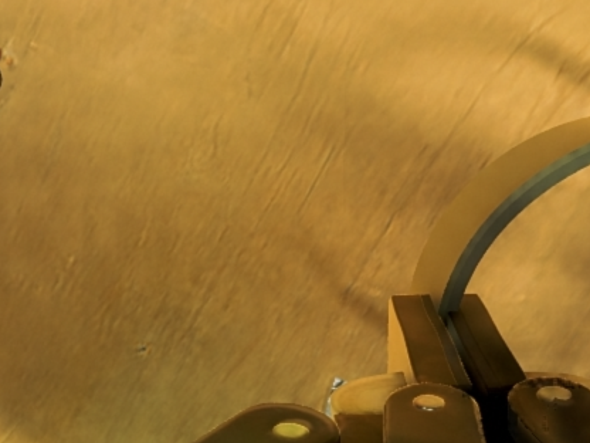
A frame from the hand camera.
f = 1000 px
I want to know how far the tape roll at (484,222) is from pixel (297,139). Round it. roughly 0.11 metres
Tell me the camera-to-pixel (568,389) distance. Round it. roughly 0.13 metres
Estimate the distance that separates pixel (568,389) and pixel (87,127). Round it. roughly 0.17 metres
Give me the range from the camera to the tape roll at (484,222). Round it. roughly 0.16 metres
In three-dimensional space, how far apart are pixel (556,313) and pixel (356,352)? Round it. roughly 0.05 metres
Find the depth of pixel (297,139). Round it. roughly 0.26 metres
